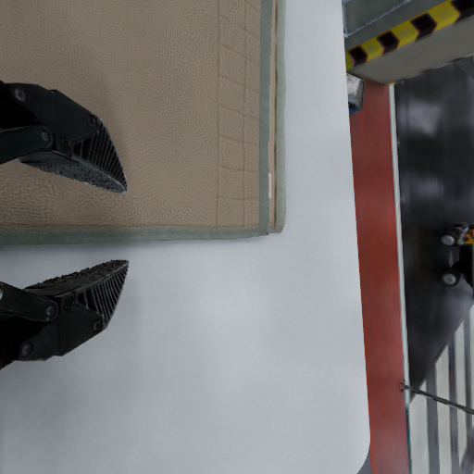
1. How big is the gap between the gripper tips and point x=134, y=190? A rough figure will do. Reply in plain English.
From the fingertips, the distance to point x=134, y=190 comes to 4 centimetres.
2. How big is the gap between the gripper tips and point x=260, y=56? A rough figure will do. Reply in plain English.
From the fingertips, the distance to point x=260, y=56 comes to 25 centimetres.
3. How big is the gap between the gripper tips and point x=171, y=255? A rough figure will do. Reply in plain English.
From the fingertips, the distance to point x=171, y=255 comes to 7 centimetres.
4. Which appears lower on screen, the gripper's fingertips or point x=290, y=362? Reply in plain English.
Point x=290, y=362 is lower in the frame.
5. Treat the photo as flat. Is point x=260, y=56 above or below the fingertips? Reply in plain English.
Point x=260, y=56 appears above the fingertips in the photo.
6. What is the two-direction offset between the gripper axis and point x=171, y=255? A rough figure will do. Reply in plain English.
The alignment correction needed for point x=171, y=255 in the gripper's frame is 1 centimetre to the right and 3 centimetres down.
